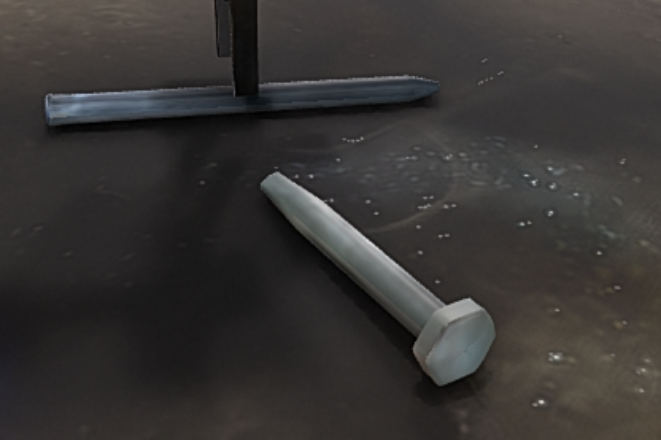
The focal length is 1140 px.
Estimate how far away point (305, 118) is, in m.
0.624
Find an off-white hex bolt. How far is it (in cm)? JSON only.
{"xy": [472, 329], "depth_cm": 44.8}
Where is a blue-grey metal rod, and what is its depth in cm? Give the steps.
Position in the image: (186, 104)
Opposite edges: (46, 110), (439, 90)
Apparent span = √((439 − 46)² + (110 − 90)²) = 394 px
Actual span ≈ 21.4 cm
Distance = focal length × actual span ÷ apparent span = 1140 × 21.4 ÷ 394 = 61.9 cm
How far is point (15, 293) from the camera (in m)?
0.472
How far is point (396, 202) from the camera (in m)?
0.564
